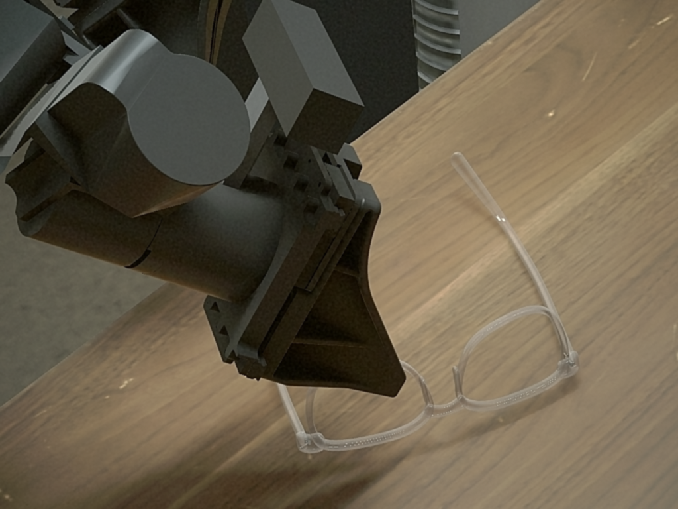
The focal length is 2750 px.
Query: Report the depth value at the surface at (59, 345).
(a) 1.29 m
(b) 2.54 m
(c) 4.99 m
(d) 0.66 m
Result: (b)
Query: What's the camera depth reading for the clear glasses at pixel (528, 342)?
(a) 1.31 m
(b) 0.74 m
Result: (a)
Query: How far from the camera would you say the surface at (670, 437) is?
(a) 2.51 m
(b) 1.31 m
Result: (b)
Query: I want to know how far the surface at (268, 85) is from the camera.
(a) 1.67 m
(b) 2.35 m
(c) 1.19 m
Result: (c)
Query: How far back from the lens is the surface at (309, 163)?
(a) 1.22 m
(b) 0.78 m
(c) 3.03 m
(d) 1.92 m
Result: (a)
